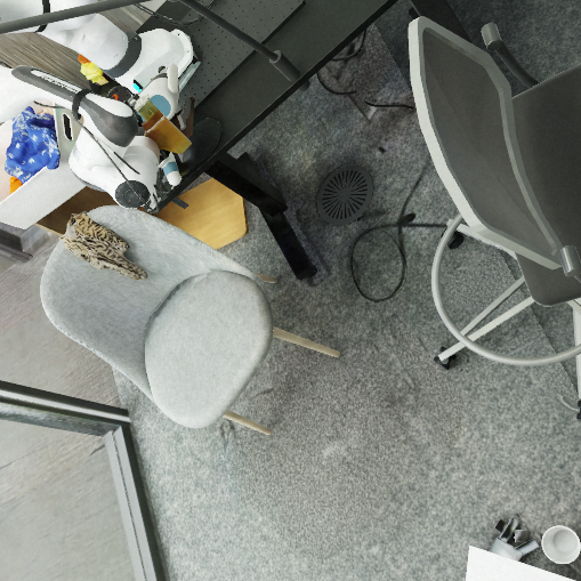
### Would you say the animal print cloth at 104,251 sits under 3.2 m away from the camera? Return a boolean.
true

### Would you say the grey chair at 207,325 sits under 4 m away from the camera? Return a boolean.
true

### Would you say the spot at 578,368 sits under 3 m away from the camera? Return a boolean.
true

### Would you say the spot at 216,139 sits under 1 m away from the camera? Return a boolean.
false

### Would you say the spot at 54,198 sits under 5 m away from the camera? Return a boolean.
true

### Would you say the spot at 10,252 sits under 6 m away from the camera? Return a boolean.
true

